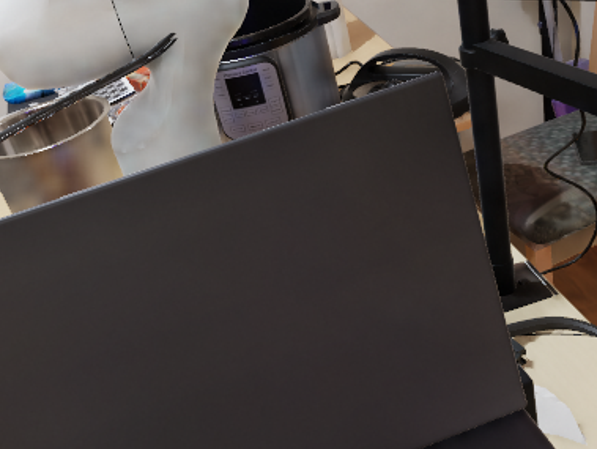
How far is the spot at (22, 181) from where the picture was taken (centimetres)? Roughly is fine. Don't use digits.
=> one hundred thirty-six centimetres
Compute the depth of the spot at (388, 35) in camera coordinates. Report lengths in centimetres. Roughly is fine. Don't use digits.
=> two hundred thirty centimetres
Guess how far the spot at (254, 14) is from the lens. Report lengths in centimetres. Roughly is fine. Don't use digits.
=> one hundred fifty-three centimetres
Distance from the spot at (430, 430) to the spot at (287, 129) (centimetres)? Roughly is fine. Don't use digits.
=> twenty-four centimetres
What's the camera depth reading for the spot at (229, 378) (centimetres)? Roughly is fine. Don't use digits.
=> fifty-four centimetres
Please tell me the depth of the spot at (196, 117) as seen from the camera. Report lengths in centimetres. Roughly is fine. Don't use digits.
=> eighty-two centimetres
Give the depth of the spot at (287, 129) relative to the camera. Report lengths in centimetres. Roughly is fine. Don't use digits.
=> fifty-one centimetres
Estimate depth: the spot at (430, 430). Report lengths in centimetres. Roughly is fine. Don't use digits.
=> fifty-seven centimetres
